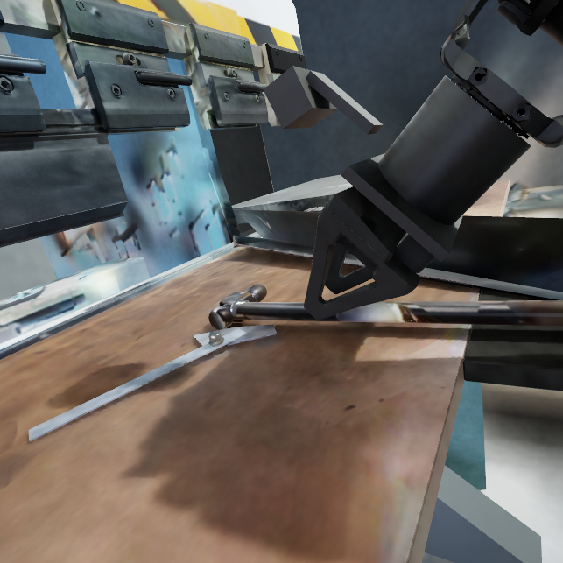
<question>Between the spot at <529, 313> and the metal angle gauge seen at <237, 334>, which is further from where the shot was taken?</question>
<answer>The metal angle gauge seen at <237, 334></answer>
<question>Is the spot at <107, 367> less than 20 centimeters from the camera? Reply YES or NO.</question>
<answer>NO</answer>
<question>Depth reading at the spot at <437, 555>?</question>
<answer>98.8 centimeters</answer>
